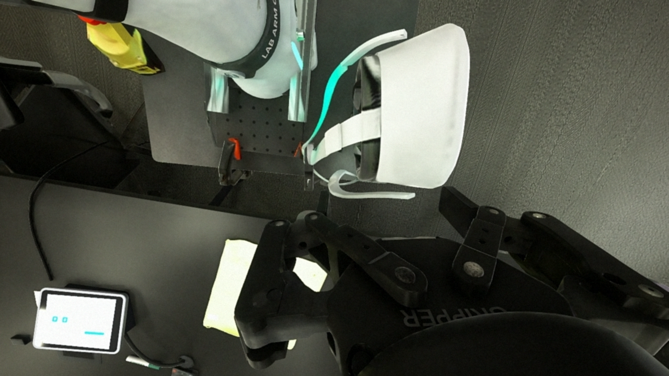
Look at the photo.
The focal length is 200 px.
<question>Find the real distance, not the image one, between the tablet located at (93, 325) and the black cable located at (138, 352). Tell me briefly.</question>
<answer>The tablet located at (93, 325) and the black cable located at (138, 352) are 16.1 centimetres apart.</answer>
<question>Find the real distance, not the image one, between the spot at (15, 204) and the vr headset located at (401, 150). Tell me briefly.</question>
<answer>The spot at (15, 204) and the vr headset located at (401, 150) are 109.0 centimetres apart.</answer>
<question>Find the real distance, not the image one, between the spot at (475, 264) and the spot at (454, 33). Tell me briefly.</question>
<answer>The spot at (475, 264) and the spot at (454, 33) are 20.8 centimetres apart.</answer>
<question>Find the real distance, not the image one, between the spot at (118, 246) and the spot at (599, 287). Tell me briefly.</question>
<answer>The spot at (118, 246) and the spot at (599, 287) are 95.4 centimetres apart.</answer>
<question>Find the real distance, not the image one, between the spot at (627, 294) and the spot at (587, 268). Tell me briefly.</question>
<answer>The spot at (627, 294) and the spot at (587, 268) are 1.1 centimetres apart.</answer>
